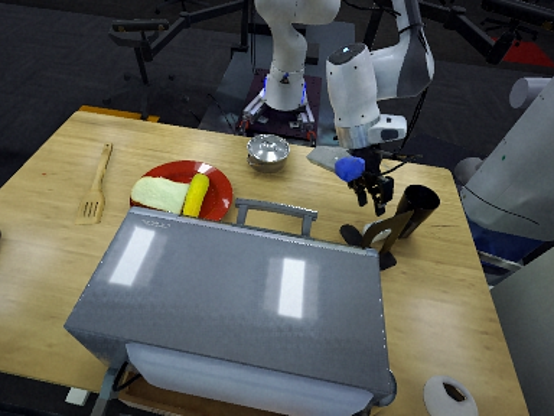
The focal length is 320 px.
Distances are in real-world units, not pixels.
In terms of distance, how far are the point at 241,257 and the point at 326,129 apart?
2.982 ft

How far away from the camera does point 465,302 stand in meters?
0.72

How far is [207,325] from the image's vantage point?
37.6 cm

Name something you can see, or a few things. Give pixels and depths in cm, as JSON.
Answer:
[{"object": "black stand", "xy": [362, 241], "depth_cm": 67.3}, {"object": "silver pot lid", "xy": [280, 150], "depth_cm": 89.6}, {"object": "gray toaster oven", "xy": [295, 341], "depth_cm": 37.9}, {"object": "wooden spatula", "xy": [97, 197], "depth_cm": 78.0}, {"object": "yellow corn", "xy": [195, 195], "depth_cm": 77.6}]

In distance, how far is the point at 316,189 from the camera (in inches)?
35.17

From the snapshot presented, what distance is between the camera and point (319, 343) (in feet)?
1.25

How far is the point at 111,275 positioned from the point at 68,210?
0.47 metres

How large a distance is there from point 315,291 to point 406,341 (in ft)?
1.11

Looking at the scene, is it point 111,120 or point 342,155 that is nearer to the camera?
point 342,155

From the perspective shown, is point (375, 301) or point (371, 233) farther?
point (371, 233)

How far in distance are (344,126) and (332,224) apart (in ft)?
0.92

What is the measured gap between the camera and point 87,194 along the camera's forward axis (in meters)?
0.78

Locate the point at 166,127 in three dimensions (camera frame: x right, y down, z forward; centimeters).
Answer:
(-35.8, -25.8, 100.1)

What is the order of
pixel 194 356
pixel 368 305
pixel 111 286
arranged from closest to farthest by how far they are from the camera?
pixel 194 356 < pixel 111 286 < pixel 368 305

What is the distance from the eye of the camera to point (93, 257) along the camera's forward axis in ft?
2.23

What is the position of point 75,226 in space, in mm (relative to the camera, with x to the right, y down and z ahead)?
(-482, 43, 726)

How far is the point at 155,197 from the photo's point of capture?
2.524 feet

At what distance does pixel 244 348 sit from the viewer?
366mm
